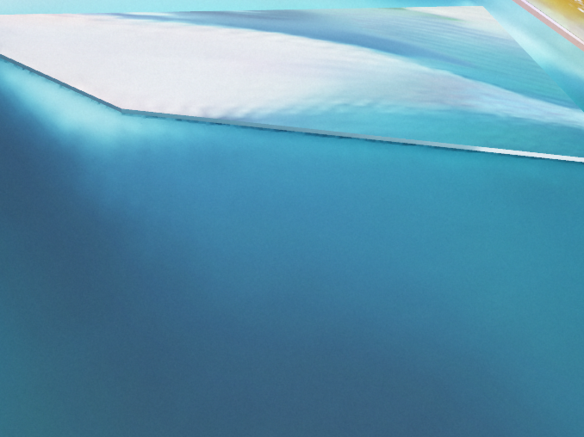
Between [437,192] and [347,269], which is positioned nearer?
[347,269]

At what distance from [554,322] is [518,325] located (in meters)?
0.012

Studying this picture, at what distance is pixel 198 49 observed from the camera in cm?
32.4

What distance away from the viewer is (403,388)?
0.828ft

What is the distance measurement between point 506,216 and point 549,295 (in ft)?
0.110

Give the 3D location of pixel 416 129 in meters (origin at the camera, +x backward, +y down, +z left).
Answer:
(-0.315, -0.032, -0.044)

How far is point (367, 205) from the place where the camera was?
0.297 meters

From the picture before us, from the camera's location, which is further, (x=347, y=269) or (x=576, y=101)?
(x=576, y=101)

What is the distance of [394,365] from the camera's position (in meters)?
0.257

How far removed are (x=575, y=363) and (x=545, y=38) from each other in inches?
6.21

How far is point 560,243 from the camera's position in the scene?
11.47 inches

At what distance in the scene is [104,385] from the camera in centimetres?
24.8

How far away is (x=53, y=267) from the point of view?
0.893ft

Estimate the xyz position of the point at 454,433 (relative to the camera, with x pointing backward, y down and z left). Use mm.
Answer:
(-244, 59, -44)

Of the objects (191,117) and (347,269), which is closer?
(347,269)

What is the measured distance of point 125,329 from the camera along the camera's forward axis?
0.853ft

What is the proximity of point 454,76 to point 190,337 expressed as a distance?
0.140 meters
